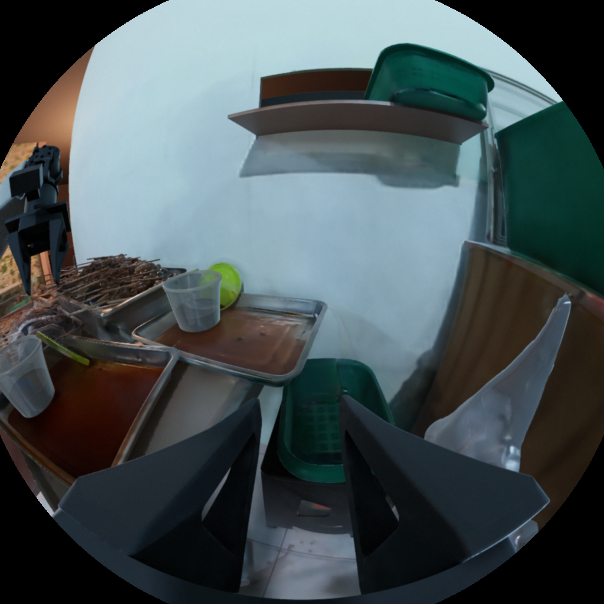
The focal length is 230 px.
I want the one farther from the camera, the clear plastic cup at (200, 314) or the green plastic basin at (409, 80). the clear plastic cup
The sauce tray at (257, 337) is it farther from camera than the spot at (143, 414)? yes
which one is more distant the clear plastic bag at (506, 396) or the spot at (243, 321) the spot at (243, 321)
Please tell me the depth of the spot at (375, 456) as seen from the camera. 4.2cm
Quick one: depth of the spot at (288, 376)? 28.3cm
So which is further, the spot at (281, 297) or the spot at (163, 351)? the spot at (281, 297)
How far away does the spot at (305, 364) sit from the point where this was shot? 53.9cm
